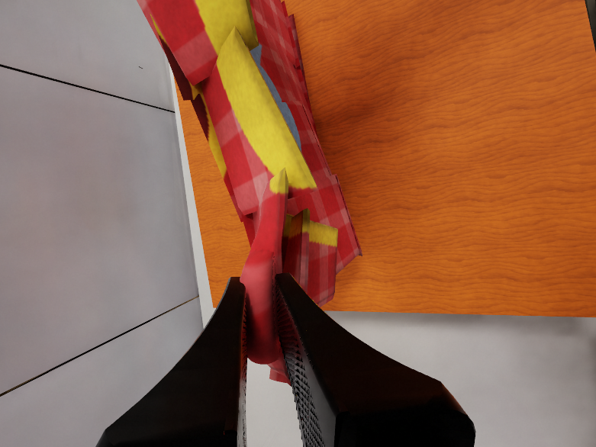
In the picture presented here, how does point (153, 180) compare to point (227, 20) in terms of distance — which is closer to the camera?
point (227, 20)

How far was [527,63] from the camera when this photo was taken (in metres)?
0.266

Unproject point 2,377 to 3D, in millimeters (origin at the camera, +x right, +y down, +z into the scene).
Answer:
(-351, 181, 317)

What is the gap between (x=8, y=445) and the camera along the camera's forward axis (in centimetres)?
32.0

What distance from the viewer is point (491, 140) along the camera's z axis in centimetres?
28.6

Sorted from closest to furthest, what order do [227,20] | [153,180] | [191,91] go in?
[227,20] → [191,91] → [153,180]

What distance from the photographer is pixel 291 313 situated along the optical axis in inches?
3.38

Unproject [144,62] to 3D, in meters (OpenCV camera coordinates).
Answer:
(-0.314, -0.327, 0.515)

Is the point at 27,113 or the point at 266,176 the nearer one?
the point at 266,176

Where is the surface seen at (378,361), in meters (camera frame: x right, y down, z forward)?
(0.016, 0.029, 0.064)

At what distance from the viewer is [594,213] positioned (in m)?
0.268

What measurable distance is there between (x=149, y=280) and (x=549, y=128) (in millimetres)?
581

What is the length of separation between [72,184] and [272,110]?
1.388 ft

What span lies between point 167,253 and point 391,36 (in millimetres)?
506

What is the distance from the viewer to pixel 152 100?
1.716 feet

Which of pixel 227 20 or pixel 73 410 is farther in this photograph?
pixel 73 410

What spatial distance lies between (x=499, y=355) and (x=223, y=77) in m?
0.457

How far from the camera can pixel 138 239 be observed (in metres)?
0.483

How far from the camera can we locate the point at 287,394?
1.773 ft

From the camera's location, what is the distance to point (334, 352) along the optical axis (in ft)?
0.223

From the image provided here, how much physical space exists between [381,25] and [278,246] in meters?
0.317

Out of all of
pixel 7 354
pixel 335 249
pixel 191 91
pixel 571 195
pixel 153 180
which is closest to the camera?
pixel 191 91

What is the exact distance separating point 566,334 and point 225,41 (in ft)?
1.542
